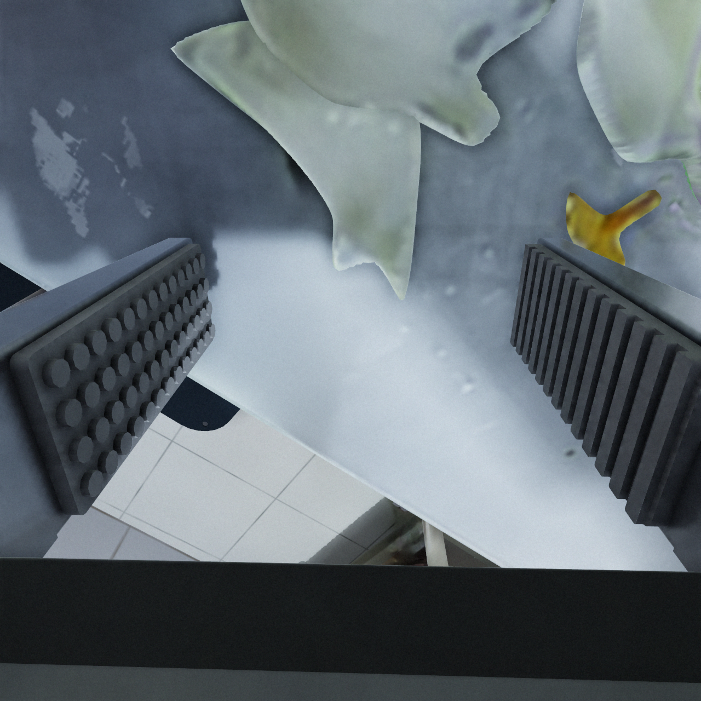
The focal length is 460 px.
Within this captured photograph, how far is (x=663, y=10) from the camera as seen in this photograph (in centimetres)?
8.2

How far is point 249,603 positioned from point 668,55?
4.41 inches

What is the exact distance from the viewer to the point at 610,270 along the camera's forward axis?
0.070 metres

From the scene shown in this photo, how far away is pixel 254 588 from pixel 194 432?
4.431ft

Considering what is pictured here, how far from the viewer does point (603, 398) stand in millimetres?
61

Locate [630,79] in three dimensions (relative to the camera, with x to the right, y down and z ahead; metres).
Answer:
(0.054, -0.052, 0.089)

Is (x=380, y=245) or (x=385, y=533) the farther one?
(x=385, y=533)

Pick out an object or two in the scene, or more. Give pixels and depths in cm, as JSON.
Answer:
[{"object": "pale onion scrap", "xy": [320, 95], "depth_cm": 9.3}, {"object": "yellow-orange scrap", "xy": [598, 225], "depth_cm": 10.9}]

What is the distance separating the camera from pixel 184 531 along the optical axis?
147.8cm

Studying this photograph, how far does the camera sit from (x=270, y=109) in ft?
0.310

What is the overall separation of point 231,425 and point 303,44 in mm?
1250

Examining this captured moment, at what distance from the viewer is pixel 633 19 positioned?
0.084 metres

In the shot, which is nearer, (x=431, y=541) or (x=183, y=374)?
(x=183, y=374)

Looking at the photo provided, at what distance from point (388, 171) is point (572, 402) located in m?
0.060

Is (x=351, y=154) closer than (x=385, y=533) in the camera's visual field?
Yes

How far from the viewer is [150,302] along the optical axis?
7.1cm

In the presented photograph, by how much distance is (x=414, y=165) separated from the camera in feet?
0.328

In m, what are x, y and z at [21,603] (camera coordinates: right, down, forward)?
(-0.015, 0.012, 0.021)
